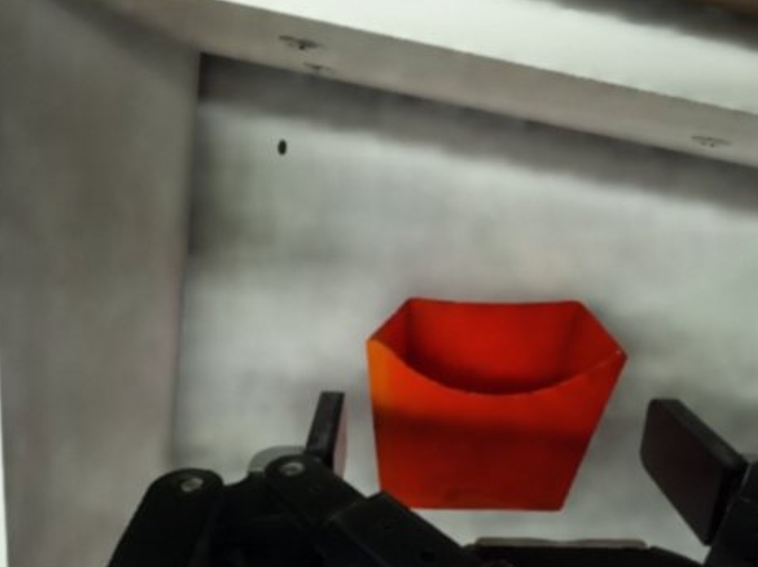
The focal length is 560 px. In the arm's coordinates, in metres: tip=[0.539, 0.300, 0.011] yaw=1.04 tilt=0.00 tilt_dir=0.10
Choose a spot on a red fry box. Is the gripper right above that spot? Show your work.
Red fry box: pixel (438, 372)
Going straight down, the gripper lands at: (477, 370)
Error right in the picture ≈ -0.013 m
Error up in the picture ≈ -0.001 m
Picture right, in the arm's axes = (cos(yaw), sin(yaw)) = (cos(1.04), sin(1.04)) = (0.506, 0.862)
Picture up, in the arm's axes = (-sin(yaw), cos(yaw)) = (-0.862, 0.506)
Move = error right · picture right + error up · picture up = -0.013 · (0.506, 0.862) + (-0.001) · (-0.862, 0.506) = (-0.006, -0.012) m
Goal = tip + move = (0.539, 0.300) + (-0.006, -0.012) = (0.533, 0.288) m
Distance to move = √((-0.006)² + (-0.012)²) = 0.013 m
Lined up (within 0.02 m)? 0.013 < 0.02, so yes
